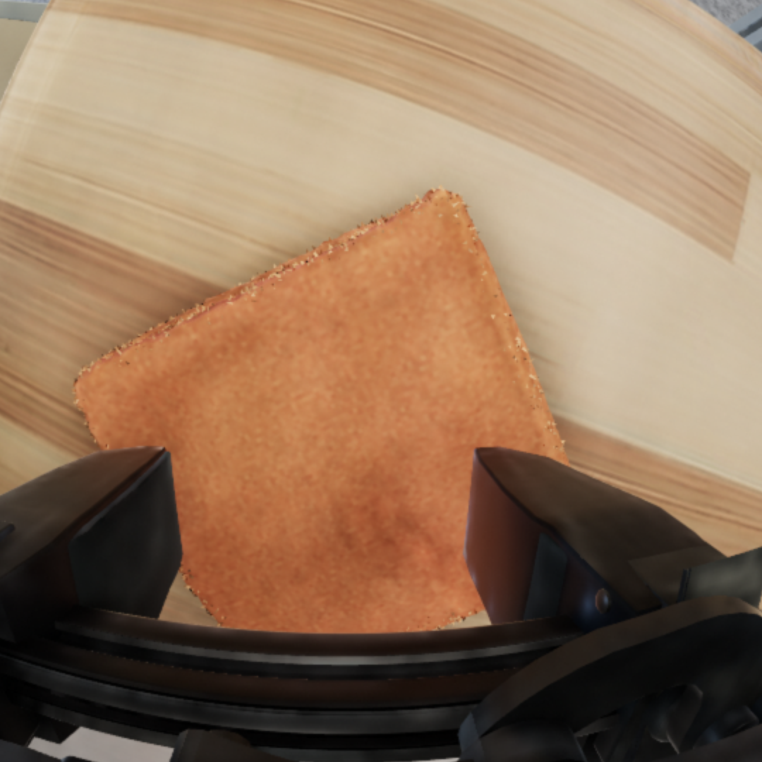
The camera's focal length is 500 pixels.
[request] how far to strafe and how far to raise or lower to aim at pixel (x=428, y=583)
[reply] right by 24 mm; down by 35 mm
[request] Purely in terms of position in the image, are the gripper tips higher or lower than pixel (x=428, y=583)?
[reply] higher
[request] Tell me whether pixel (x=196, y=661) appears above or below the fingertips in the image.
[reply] below
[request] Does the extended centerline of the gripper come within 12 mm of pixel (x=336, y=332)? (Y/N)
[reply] N
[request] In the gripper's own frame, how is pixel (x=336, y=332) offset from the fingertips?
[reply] right by 2 mm; up by 28 mm; forward by 25 mm
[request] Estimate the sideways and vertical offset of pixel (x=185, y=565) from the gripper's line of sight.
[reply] left by 35 mm; down by 29 mm
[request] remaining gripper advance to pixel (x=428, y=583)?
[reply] 26 mm
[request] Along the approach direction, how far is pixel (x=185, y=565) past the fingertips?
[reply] 24 mm
